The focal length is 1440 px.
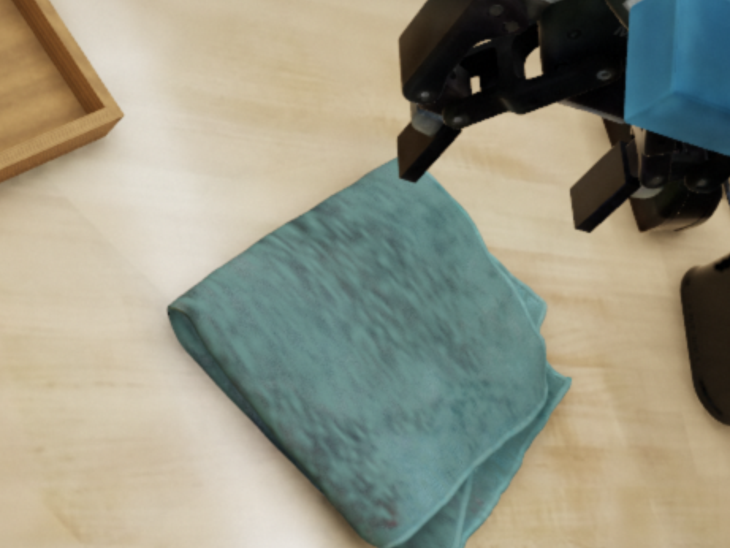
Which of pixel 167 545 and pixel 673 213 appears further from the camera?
pixel 673 213

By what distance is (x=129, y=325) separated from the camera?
747mm

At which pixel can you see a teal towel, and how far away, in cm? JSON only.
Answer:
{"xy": [387, 379], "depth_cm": 79.4}

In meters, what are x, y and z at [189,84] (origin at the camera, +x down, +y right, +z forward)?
(-0.110, -0.102, 0.833)

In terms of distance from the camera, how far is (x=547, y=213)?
965mm

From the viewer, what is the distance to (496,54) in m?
0.532

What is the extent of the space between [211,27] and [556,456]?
334 millimetres

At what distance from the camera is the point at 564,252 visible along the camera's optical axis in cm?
95.9

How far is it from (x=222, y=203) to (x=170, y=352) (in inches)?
4.02

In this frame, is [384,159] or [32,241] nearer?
[32,241]

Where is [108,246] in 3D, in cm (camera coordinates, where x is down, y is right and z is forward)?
(-1.5, -13.5, 75.9)

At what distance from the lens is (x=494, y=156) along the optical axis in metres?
0.958

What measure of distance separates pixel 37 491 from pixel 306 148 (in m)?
0.283

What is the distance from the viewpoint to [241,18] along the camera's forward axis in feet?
2.878

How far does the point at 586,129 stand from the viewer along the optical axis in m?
1.024

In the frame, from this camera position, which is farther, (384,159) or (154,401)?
(384,159)

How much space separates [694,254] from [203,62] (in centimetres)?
39.9

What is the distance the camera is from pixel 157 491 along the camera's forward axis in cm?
71.9
